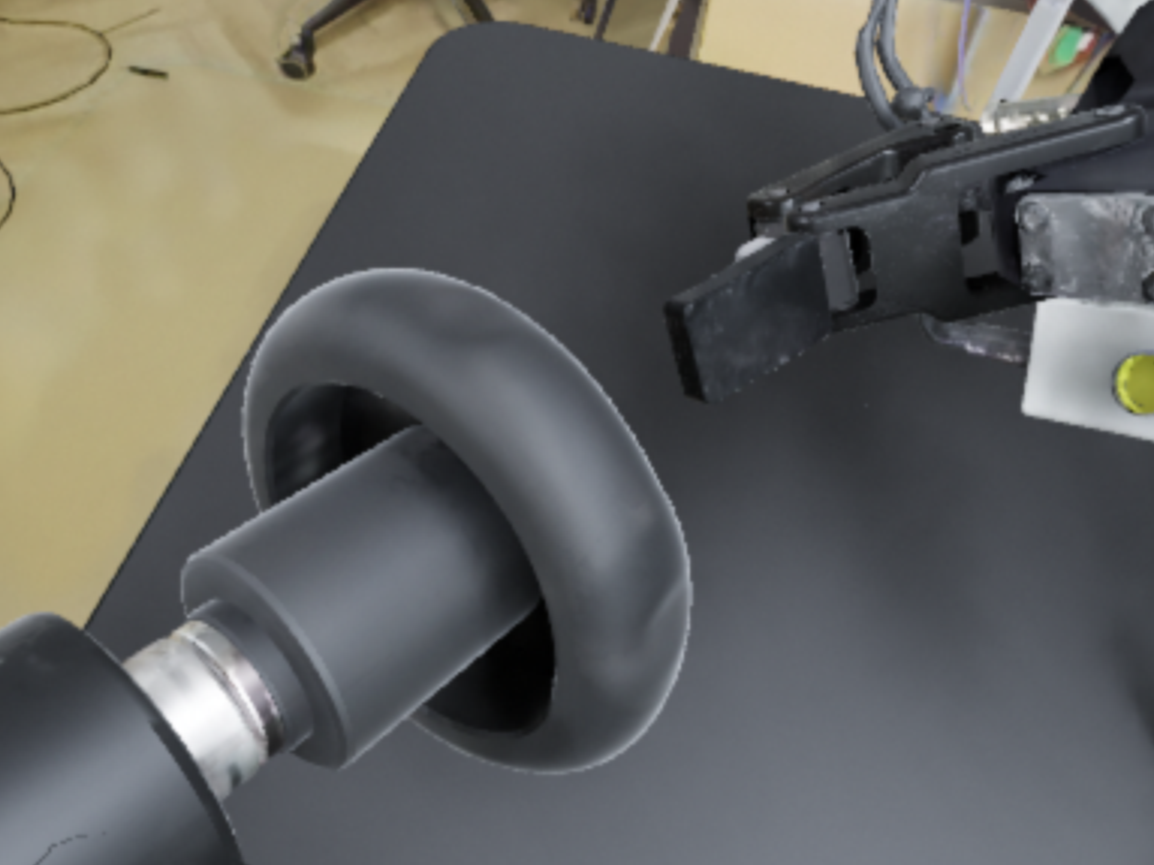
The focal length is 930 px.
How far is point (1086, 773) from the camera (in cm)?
33.3
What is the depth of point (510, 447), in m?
0.097
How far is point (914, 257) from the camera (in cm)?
19.3
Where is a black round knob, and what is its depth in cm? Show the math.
Pixel: (384, 504)
Opposite edges: (394, 726), (533, 320)
Apparent span = √((533 - 394)² + (726 - 320)²) = 429 px
Actual span ≈ 4.9 cm
Distance from the camera = focal length × actual span / apparent span = 930 × 4.9 / 429 = 10.6 cm
